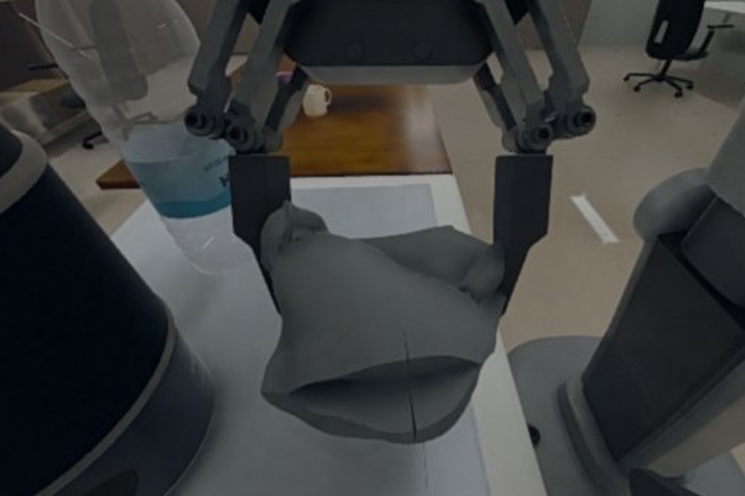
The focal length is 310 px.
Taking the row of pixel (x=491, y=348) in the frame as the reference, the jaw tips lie below it.
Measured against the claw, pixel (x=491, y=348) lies right.
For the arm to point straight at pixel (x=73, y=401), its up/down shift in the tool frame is 1 cm down.
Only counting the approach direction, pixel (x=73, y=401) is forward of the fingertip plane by 4 cm.
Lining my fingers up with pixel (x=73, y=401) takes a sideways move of 10 cm to the left.
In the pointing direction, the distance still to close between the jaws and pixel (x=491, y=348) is 3 cm.
